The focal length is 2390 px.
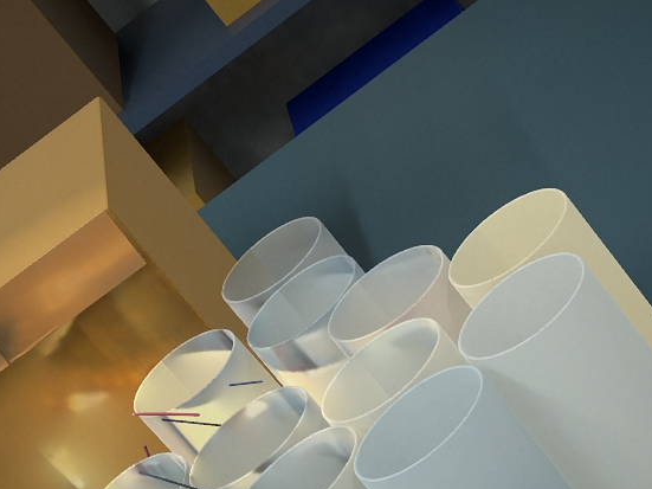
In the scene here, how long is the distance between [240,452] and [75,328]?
35.1cm

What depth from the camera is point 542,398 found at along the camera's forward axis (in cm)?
130.7

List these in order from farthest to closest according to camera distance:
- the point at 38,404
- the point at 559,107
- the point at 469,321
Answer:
the point at 559,107 > the point at 38,404 > the point at 469,321

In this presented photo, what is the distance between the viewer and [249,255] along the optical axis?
5.460 feet

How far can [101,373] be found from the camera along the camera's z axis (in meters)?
1.799

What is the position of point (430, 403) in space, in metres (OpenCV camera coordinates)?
(0.058, 0.089, 1.337)

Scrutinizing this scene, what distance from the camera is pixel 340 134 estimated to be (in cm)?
229.4

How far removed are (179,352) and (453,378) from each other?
0.330m

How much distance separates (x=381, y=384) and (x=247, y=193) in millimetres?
922

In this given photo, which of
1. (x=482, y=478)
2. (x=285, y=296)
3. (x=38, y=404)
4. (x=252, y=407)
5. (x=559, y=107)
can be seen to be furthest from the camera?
(x=559, y=107)

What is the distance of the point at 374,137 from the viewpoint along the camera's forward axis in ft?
7.307

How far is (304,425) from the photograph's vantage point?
139.5cm

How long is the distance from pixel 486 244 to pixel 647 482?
0.197 m

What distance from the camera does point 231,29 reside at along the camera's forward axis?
3416 mm

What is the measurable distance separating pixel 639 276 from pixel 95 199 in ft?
1.347

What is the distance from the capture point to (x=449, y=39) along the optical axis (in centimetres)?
230.5

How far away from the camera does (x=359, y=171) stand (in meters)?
2.186

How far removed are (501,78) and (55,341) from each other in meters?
0.549

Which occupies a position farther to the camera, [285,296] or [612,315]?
[285,296]

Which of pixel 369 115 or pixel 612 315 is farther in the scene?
pixel 369 115

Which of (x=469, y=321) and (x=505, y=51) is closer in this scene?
(x=469, y=321)

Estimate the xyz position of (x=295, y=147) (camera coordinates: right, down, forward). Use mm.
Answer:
(-30, -95, 2348)

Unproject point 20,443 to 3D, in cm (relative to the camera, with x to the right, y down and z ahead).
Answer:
(-23.2, 15.1, 181.5)
